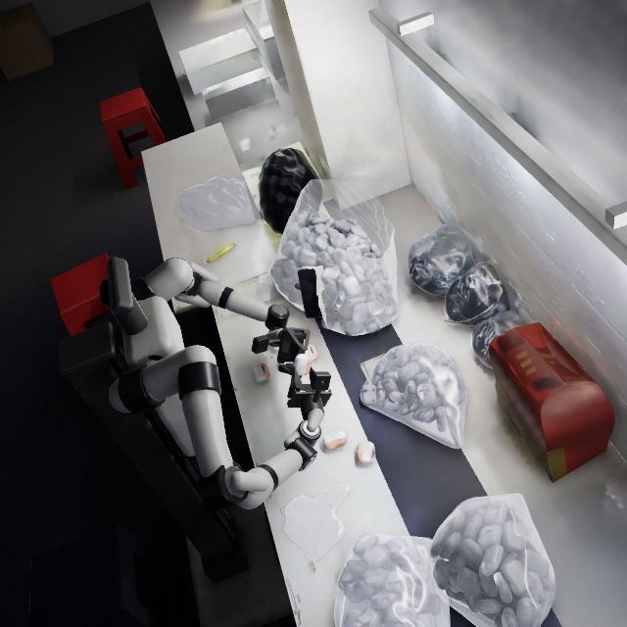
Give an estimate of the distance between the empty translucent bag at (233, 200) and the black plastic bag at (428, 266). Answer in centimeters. 93 cm.
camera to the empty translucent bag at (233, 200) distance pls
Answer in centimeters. 267 cm.
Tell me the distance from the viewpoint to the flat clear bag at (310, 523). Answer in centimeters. 167 cm.
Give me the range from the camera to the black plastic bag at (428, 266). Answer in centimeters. 206 cm.
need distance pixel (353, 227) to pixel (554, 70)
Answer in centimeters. 100 cm.
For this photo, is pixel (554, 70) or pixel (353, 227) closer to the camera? Pixel (554, 70).
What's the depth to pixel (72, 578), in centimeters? 207 cm.
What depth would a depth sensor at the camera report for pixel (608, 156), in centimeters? 118 cm.
